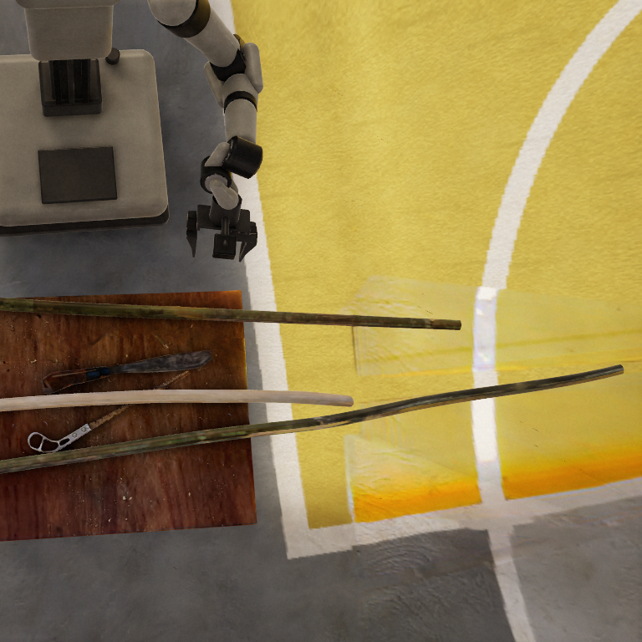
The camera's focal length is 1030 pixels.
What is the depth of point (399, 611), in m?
2.828
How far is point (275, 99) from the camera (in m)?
3.053
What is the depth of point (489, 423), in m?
2.954
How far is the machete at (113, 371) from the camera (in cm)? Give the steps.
Real size ≈ 35.9 cm
Opposite edges: (42, 384), (211, 355)
Size in the image = √((211 − 42)² + (384 − 355)²) = 171 px
Distance = focal length × real size ÷ size in the image = 1030 × 35.9 ÷ 171 = 216.2 cm
